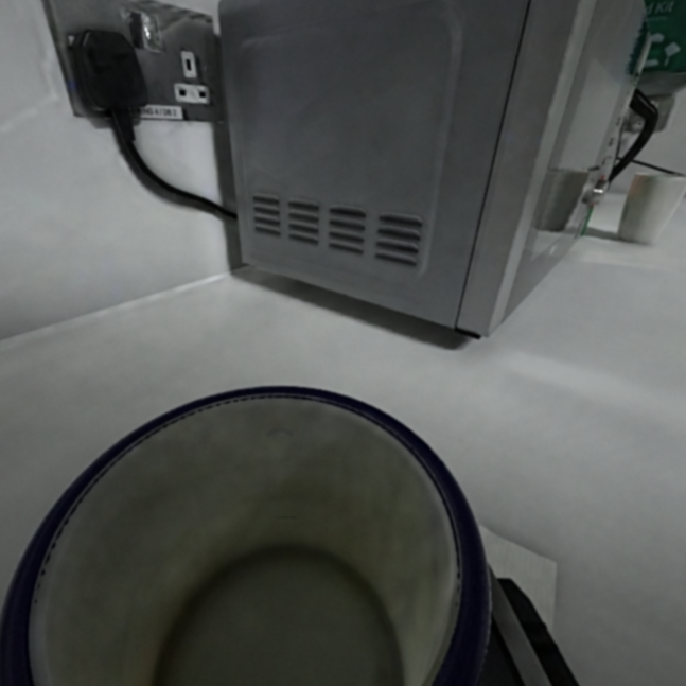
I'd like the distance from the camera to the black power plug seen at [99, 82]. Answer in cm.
27.0cm from the camera.
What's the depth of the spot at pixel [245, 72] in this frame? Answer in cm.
Its depth is about 32.1cm.
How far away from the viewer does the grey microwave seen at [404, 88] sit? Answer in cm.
Depth: 25.1cm.
